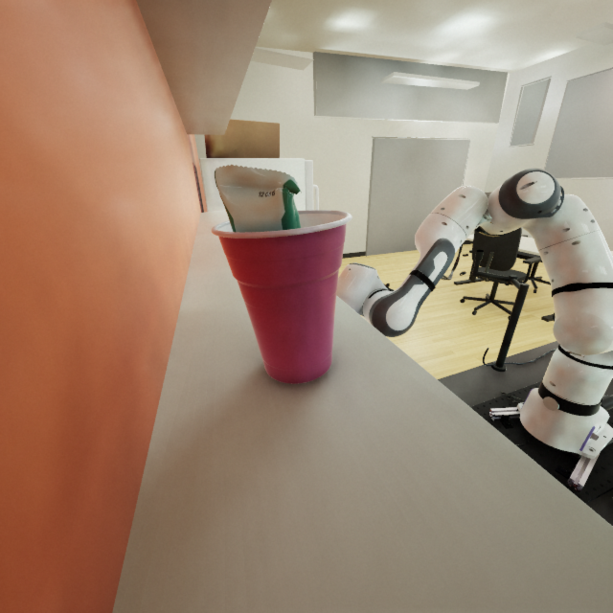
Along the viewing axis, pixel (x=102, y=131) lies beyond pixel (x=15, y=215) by nine centimetres.
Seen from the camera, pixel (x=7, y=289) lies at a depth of eight centimetres.
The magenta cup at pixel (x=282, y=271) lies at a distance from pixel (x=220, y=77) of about eighty-four centimetres.
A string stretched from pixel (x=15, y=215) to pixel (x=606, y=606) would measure twenty-four centimetres.
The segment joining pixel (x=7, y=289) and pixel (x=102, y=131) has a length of sixteen centimetres.
